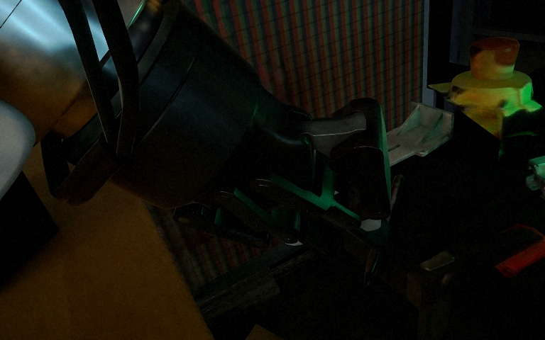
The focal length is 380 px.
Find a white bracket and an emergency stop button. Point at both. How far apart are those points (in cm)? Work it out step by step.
White bracket: pixel (428, 119), depth ≈ 41.7 cm
Emergency stop button: pixel (494, 83), depth ≈ 33.9 cm
Difference across the image ≈ 3.5 cm
Depth difference = 41.7 - 33.9 = 7.8 cm
Total distance = √(difference across the image² + depth difference²) = √(3.5² + 7.8²) = 8.5 cm
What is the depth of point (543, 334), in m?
0.21
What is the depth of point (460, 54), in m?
1.72
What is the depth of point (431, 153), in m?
0.39
